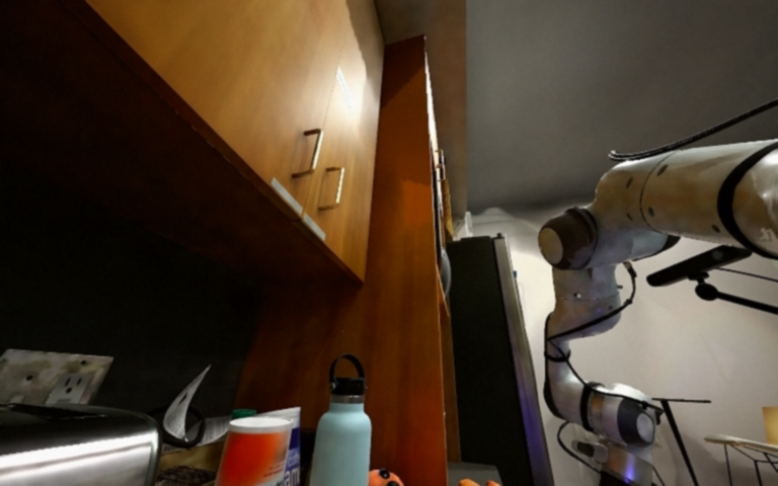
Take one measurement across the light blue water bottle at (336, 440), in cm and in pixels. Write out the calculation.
Actual span ~ 6.9 cm
Opposite edges: (316, 439), (370, 442)
Apparent span = sqrt((370 - 316)**2 + (442 - 439)**2) = 54 px
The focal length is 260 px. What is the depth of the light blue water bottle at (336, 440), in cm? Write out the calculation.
Depth = focal length * actual span / apparent span = 260 * 6.9 / 54 = 33.2 cm
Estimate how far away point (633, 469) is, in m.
0.519
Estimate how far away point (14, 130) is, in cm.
28.2
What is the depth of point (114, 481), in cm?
19.6
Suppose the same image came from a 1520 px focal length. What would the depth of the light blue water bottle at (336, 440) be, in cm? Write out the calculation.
Depth = focal length * actual span / apparent span = 1520 * 6.9 / 54 = 194.2 cm
